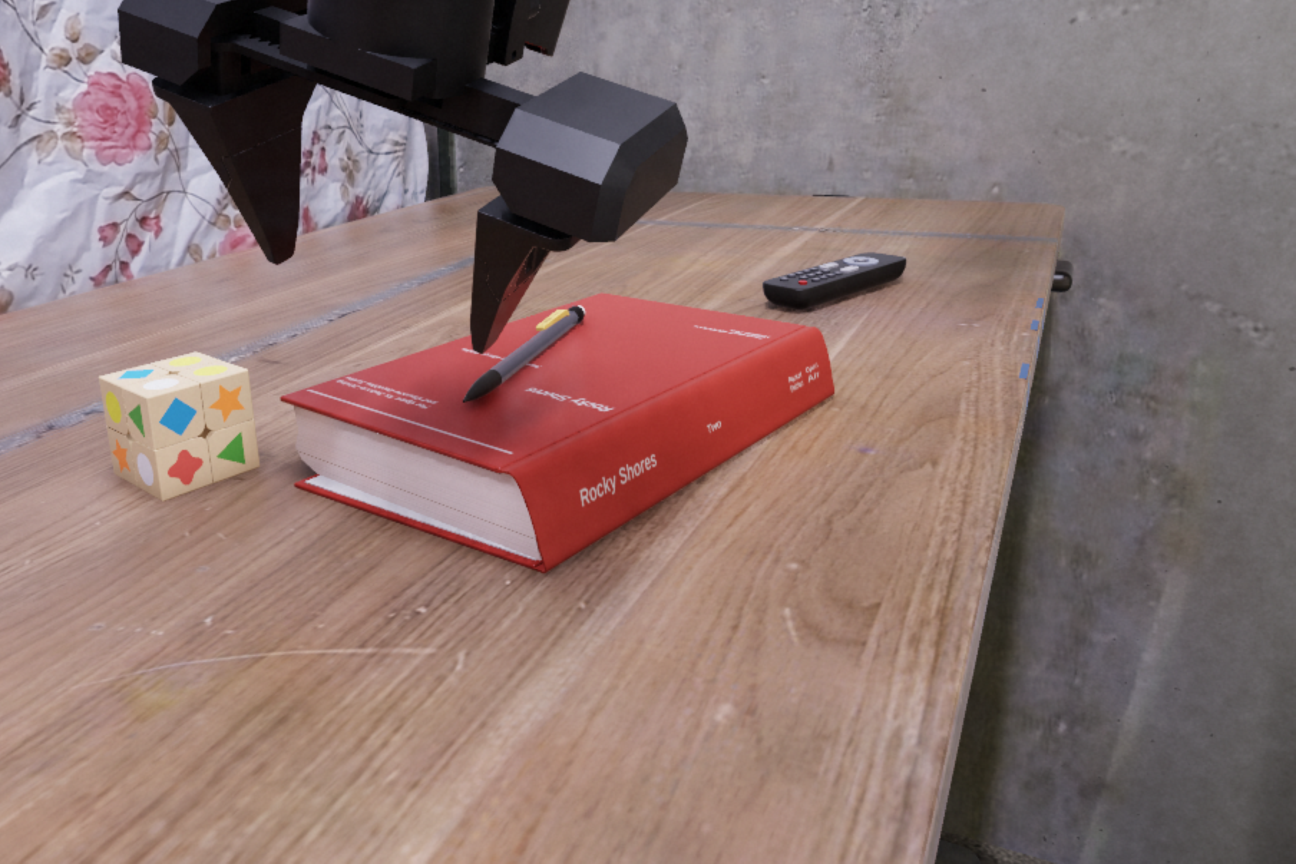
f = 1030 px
[INFO] breadth of the puzzle cube: 0.067 m
[INFO] farther target (the black tv remote, the red book): the black tv remote
